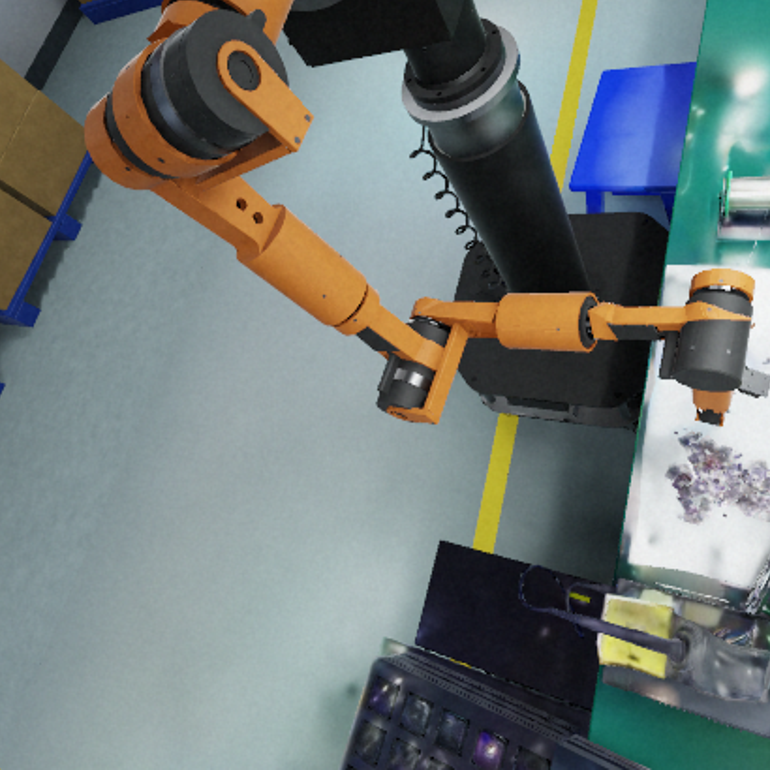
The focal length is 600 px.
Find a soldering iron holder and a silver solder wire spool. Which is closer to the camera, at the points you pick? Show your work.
Soldering iron holder: pixel (703, 662), depth ≈ 62.9 cm
Silver solder wire spool: pixel (742, 211), depth ≈ 94.6 cm
Compare the depths: 62.9 < 94.6
Closer: soldering iron holder
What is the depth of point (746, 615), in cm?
68.1
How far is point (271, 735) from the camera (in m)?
1.681
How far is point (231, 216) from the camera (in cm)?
51.3
